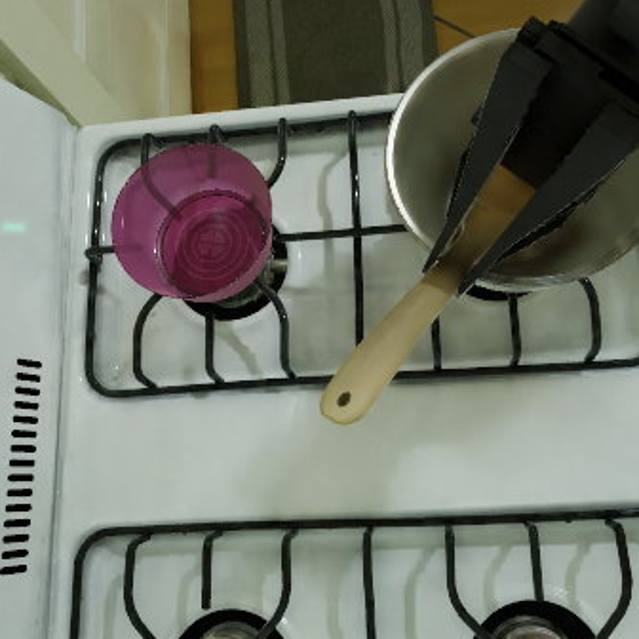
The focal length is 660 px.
* **point x=503, y=497–the pink bowl at x=219, y=196 distance:** 32 cm.
* **the burner grate at x=293, y=381 camera distance:** 52 cm.
* **camera range to the pink bowl at x=219, y=196:** 54 cm.
* **real distance the burner grate at x=293, y=381 to point x=580, y=552:** 25 cm.
* **farthest of point x=569, y=107 and point x=503, y=497:** Point x=503, y=497.
* **farther from lens, point x=31, y=464 or point x=426, y=269:** Point x=31, y=464.
* **measured depth of point x=234, y=592:** 51 cm.
* **point x=202, y=375 distance to camera:** 56 cm.
